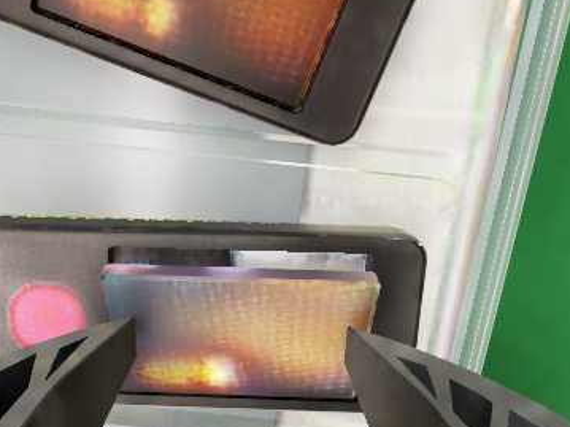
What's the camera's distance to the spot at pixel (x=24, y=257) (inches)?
around 4.6 inches
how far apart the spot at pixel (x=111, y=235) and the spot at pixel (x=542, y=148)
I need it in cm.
around 13.0 centimeters
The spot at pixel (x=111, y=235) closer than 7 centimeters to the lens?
no
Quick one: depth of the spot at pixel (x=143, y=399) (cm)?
around 13.1 centimeters
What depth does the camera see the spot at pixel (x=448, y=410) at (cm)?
around 7.8 centimeters
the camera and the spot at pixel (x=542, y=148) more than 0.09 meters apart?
yes
